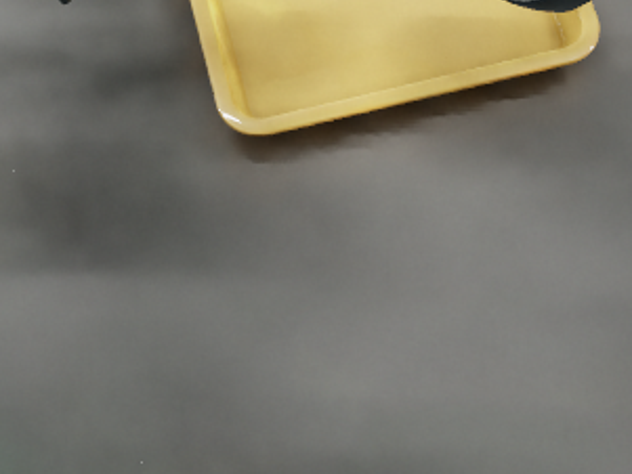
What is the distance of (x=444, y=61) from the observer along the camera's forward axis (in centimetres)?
98.8

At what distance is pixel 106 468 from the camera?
860mm

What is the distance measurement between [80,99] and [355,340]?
0.33 m

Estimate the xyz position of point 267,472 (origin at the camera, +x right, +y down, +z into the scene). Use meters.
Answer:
(-0.037, 0.183, 0.858)

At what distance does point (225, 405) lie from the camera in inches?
34.57

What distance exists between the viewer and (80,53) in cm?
100.2

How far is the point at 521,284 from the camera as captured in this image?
914mm

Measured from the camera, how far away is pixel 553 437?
0.87 metres

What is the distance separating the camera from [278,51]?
99.4 centimetres

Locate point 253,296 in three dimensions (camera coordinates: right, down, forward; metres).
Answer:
(-0.052, 0.049, 0.913)

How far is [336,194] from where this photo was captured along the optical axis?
947 mm

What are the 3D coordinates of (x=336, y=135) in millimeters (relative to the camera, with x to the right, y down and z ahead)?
(18, -87, 967)

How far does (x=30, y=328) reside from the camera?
0.90 m

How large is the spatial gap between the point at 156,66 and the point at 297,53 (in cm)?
12.5
